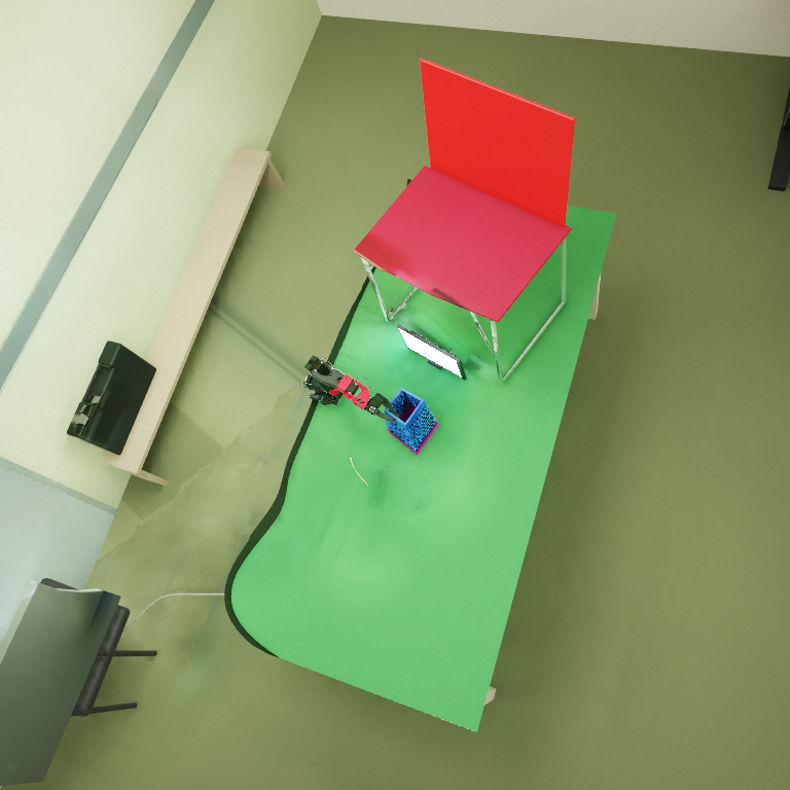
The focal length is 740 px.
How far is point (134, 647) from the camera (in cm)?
325.0
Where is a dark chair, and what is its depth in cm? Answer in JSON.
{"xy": [36, 712], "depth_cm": 255.0}
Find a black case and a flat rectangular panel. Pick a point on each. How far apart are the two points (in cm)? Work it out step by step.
Black case: pixel (94, 414), depth ~ 299.9 cm
Flat rectangular panel: pixel (452, 365), depth ~ 245.3 cm
Gap in the image plane ~ 141.3 cm
Depth gap = 299.9 - 245.3 = 54.6 cm
Straight-line distance = sqrt(gap in the image plane**2 + depth gap**2) = sqrt(141.3**2 + 54.6**2) = 151.5 cm
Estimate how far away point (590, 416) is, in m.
3.144
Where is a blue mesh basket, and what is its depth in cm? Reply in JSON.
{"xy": [411, 417], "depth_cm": 233.6}
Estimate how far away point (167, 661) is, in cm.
319.8
